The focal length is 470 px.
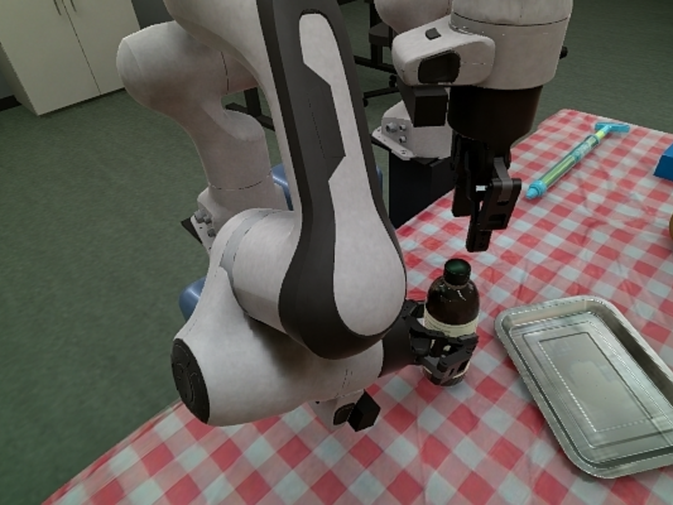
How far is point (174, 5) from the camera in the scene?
0.320 meters

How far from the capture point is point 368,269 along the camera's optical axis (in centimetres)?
29.7

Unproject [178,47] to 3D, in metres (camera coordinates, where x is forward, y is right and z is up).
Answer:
(0.616, -0.206, 0.268)

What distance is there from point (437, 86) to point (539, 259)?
524 mm

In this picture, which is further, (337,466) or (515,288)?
(515,288)

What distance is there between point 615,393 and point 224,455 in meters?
0.497

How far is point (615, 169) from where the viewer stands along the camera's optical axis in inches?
38.73

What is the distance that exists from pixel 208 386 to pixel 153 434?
32.4cm

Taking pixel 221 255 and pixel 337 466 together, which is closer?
pixel 221 255

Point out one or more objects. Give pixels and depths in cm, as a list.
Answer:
- toy water gun [602, 128]: 108.3 cm
- dark brown tea bottle [458, 314]: 52.2 cm
- silver metal tray [652, 413]: 56.0 cm

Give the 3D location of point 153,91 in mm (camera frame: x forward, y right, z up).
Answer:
(625, -242, 213)

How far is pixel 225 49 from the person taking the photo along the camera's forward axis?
0.310 meters

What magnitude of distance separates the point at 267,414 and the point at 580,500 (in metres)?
0.369

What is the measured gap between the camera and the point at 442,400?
0.602 meters

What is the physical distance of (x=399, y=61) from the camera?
358 mm

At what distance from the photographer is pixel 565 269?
30.18 inches

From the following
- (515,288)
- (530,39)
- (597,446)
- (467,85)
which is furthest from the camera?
(515,288)

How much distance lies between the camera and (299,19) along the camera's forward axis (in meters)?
0.281
